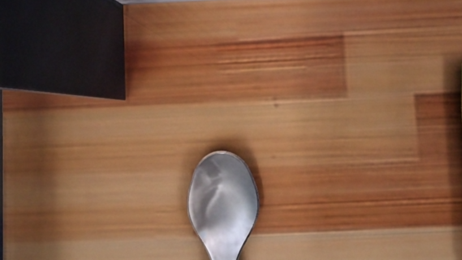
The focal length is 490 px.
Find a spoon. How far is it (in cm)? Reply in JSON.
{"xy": [237, 207], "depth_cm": 22.6}
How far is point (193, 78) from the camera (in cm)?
23.3
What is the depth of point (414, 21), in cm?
23.1
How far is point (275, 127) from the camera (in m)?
0.230
